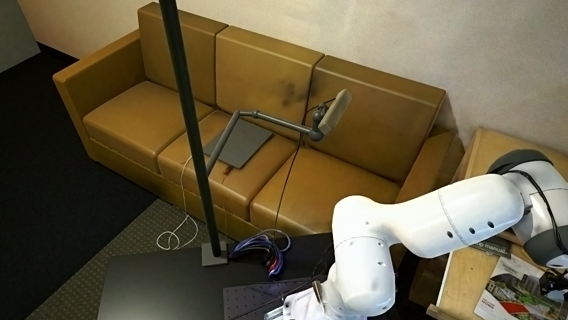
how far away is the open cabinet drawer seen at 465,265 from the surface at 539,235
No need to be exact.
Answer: About 0.7 m, straight-line.
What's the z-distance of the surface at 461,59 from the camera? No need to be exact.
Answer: Looks like 1.6 m.
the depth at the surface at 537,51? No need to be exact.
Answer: It's 1.4 m away.
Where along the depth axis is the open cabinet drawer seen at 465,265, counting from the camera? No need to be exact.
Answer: Maybe 1.3 m.
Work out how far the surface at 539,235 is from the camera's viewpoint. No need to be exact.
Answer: 0.6 m from the camera.
